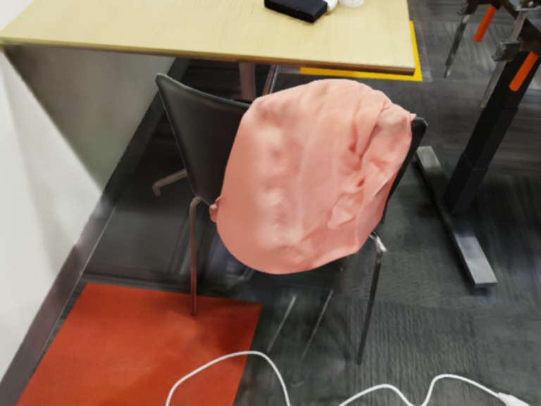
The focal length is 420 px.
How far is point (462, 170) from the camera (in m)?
1.299
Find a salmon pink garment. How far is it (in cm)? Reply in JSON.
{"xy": [283, 175], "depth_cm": 62.7}
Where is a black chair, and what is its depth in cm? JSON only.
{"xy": [206, 144], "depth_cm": 75.8}
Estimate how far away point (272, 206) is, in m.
0.663
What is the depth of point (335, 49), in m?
0.871
